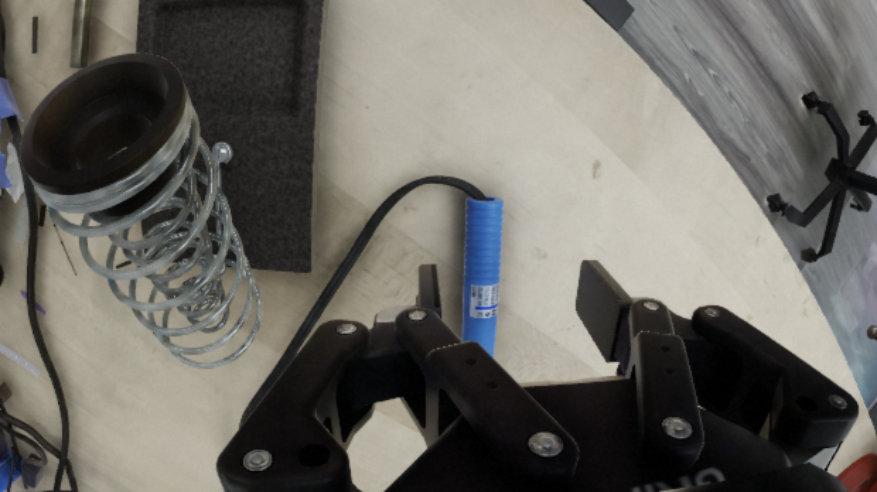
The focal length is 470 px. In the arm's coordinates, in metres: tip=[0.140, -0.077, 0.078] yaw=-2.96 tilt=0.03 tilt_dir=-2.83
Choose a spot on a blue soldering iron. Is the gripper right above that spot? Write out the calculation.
Blue soldering iron: pixel (491, 221)
Spot straight below the gripper: (491, 252)
Error right in the picture ≈ 0.000 m
Error up in the picture ≈ 0.014 m
Picture right, in the arm's axes = (cos(yaw), sin(yaw)) = (cos(-2.96), sin(-2.96)) = (-0.984, -0.181)
Picture up, in the arm's axes = (-sin(yaw), cos(yaw)) = (0.181, -0.984)
Move = error right × picture right + error up × picture up = 0.000 × (-0.984, -0.181) + 0.014 × (0.181, -0.984) = (0.003, -0.014) m
New position = tip + move = (0.140, -0.077) + (0.003, -0.014) = (0.143, -0.091) m
Length of the move = √(0.003² + (-0.014)²) = 0.014 m
Lined up (within 0.02 m)? 0.014 < 0.02, so yes
